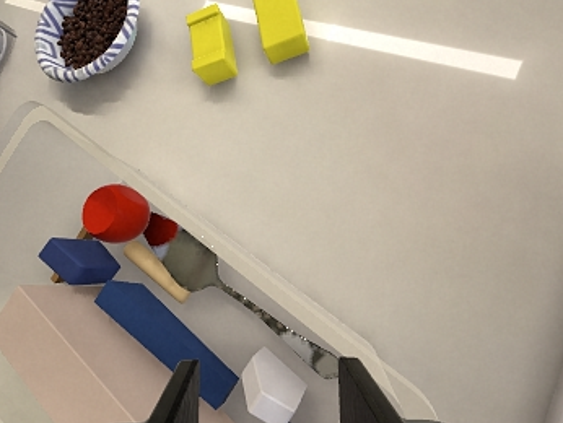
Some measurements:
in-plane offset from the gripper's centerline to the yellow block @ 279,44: right 2 cm, up 21 cm
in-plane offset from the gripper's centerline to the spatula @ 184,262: left 7 cm, up 1 cm
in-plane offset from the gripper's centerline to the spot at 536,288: right 18 cm, up 1 cm
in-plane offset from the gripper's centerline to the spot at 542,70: right 21 cm, up 16 cm
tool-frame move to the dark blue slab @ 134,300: left 11 cm, down 2 cm, forward 18 cm
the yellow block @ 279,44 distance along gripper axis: 17 cm
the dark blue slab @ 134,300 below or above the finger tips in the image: above
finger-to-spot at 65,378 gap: 20 cm
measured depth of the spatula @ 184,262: 29 cm
